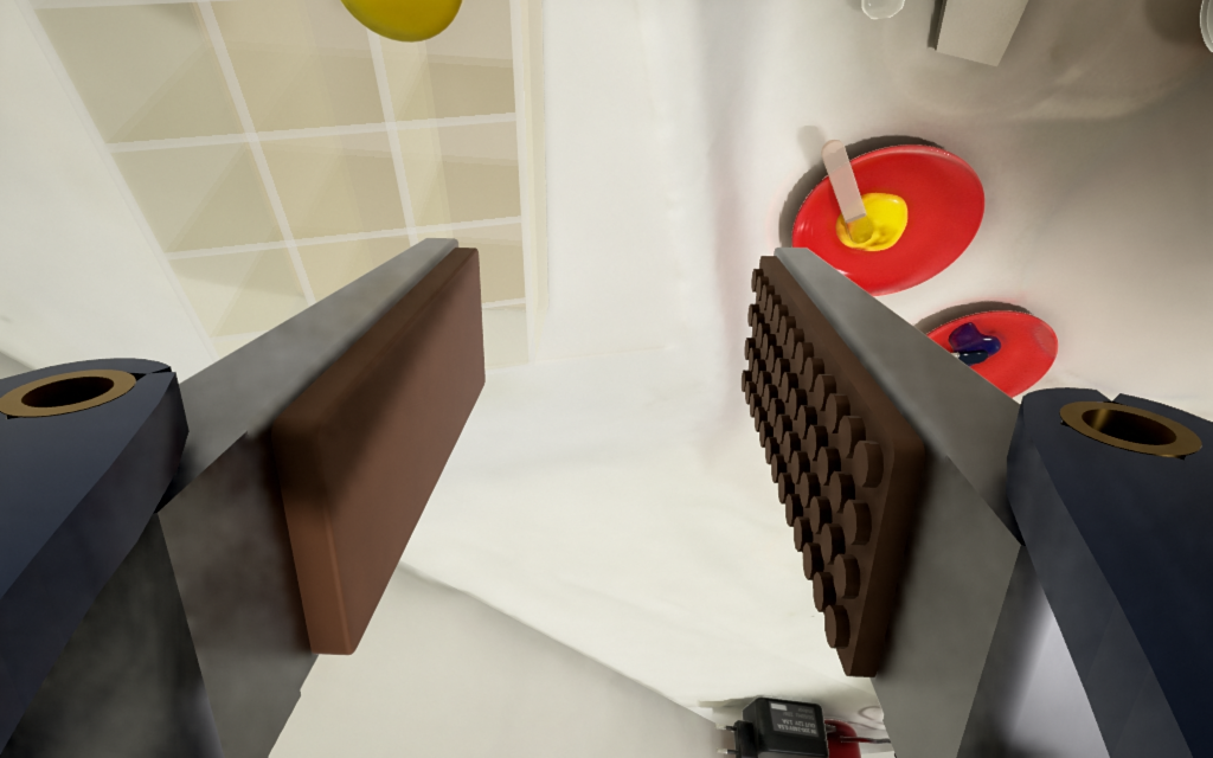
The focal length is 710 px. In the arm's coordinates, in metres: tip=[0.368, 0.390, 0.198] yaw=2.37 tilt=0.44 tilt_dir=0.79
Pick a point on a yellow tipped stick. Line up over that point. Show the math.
Yellow tipped stick: pixel (833, 151)
Spot straight below the gripper: (630, 3)
Error right in the image ≈ 0.062 m
Error up in the image ≈ -0.047 m
Image right, in the arm's axes = (cos(yaw), sin(yaw)) = (cos(2.37), sin(2.37)) = (-0.717, 0.697)
Image up, in the arm's axes = (-sin(yaw), cos(yaw)) = (-0.697, -0.717)
Move = error right × image right + error up × image up = 0.062 × (-0.717, 0.697) + (-0.047) × (-0.697, -0.717) = (-0.012, 0.077) m
Target = tip + move = (0.368, 0.390) + (-0.012, 0.077) = (0.356, 0.467) m
Distance to move = √((-0.012)² + 0.077²) = 0.078 m
Lined up to begin with (within 0.02 m)? 0.078 ≥ 0.02, so no
